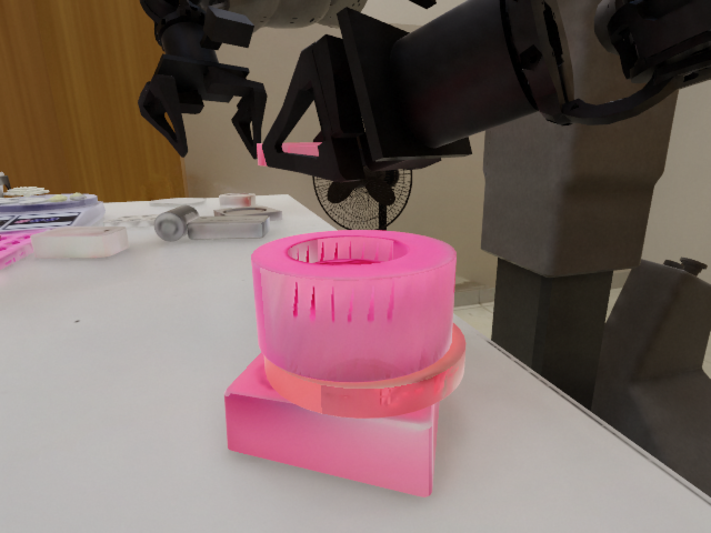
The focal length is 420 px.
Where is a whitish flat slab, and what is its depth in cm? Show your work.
Location: (191, 200)
Endpoints: (148, 202), (206, 202)
Apparent size = 206 − 148 = 58 px
Real size ≈ 10.2 cm
Distance from the camera = focal length × real size / apparent size = 420 × 10.2 / 58 = 73.9 cm
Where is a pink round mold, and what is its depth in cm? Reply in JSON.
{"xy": [397, 279], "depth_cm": 12.5}
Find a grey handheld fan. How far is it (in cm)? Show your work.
Location: (210, 225)
Endpoints: (154, 224), (269, 220)
Apparent size = √((269 − 154)² + (224 − 220)²) = 115 px
Real size ≈ 12.9 cm
Distance from the camera = focal length × real size / apparent size = 420 × 12.9 / 115 = 47.1 cm
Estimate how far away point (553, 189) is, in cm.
51.9
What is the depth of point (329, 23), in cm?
81.3
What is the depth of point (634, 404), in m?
0.676
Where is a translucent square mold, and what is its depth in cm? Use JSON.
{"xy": [90, 237], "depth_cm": 41.2}
